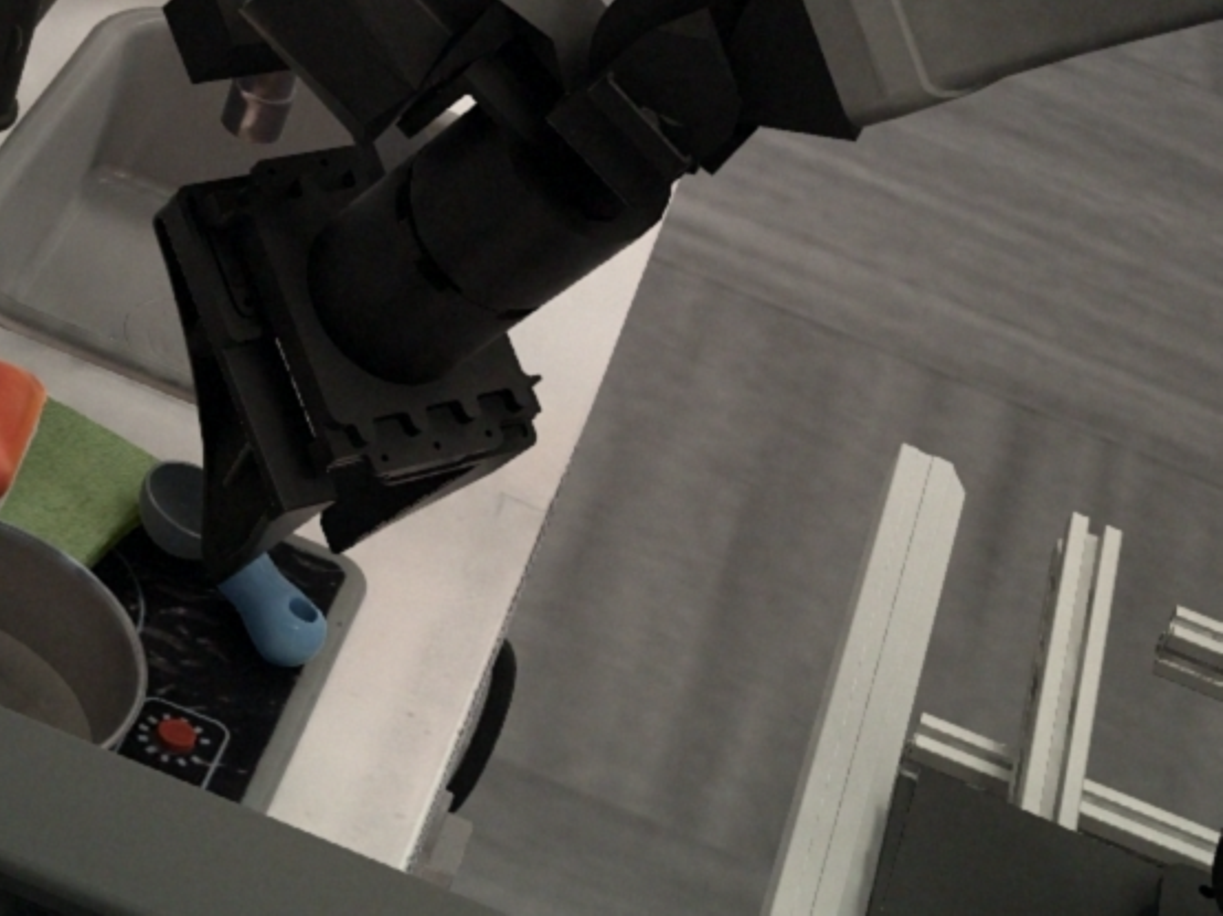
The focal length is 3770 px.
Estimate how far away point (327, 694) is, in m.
1.183
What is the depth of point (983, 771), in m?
1.276
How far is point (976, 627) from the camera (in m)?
2.464
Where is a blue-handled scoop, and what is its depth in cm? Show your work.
Location: (292, 632)
Edge pixels: (248, 633), (304, 594)
Apparent span = √((304 − 248)² + (633 − 594)²) = 68 px
Physical span ≈ 2.1 cm
Depth = focal length × physical span / apparent span = 3770 × 2.1 / 68 = 116.4 cm
